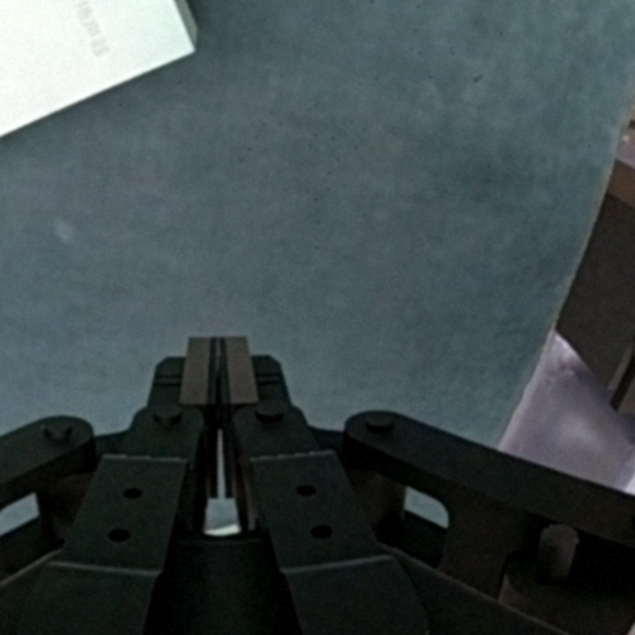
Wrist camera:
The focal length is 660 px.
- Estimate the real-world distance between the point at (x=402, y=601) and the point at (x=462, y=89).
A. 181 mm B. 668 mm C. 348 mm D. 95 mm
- C.
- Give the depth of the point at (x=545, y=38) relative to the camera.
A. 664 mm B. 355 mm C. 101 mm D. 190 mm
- B.
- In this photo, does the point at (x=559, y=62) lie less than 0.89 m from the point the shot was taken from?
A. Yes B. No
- A.
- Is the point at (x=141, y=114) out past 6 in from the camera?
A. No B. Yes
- B.
